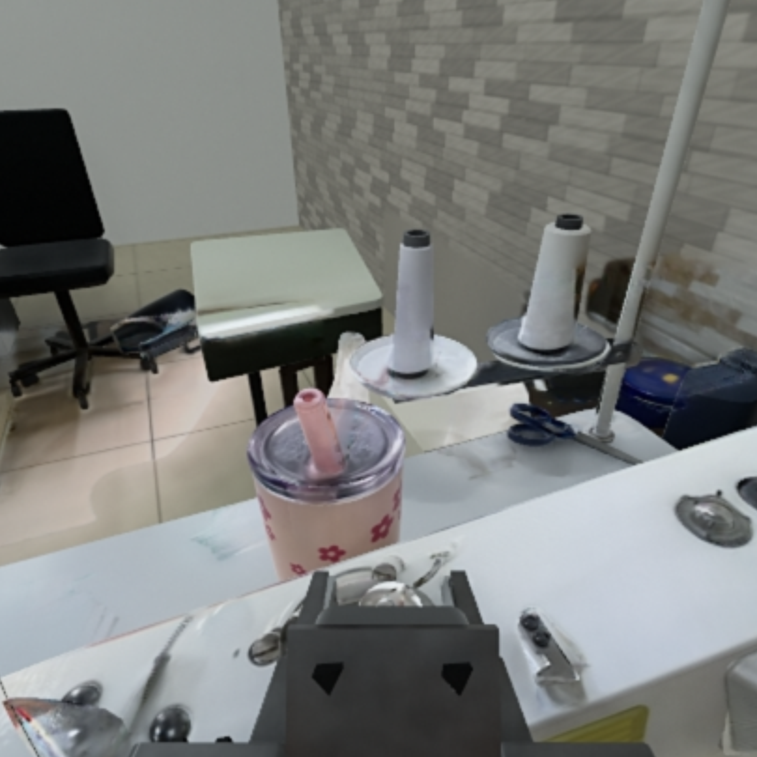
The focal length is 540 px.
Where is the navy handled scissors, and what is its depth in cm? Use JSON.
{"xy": [542, 421], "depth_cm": 63.3}
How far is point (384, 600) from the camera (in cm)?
15.6
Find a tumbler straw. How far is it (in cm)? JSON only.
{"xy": [307, 412], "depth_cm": 26.4}
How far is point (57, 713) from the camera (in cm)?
12.8
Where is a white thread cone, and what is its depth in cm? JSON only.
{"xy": [410, 320], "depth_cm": 46.4}
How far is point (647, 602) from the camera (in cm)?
18.8
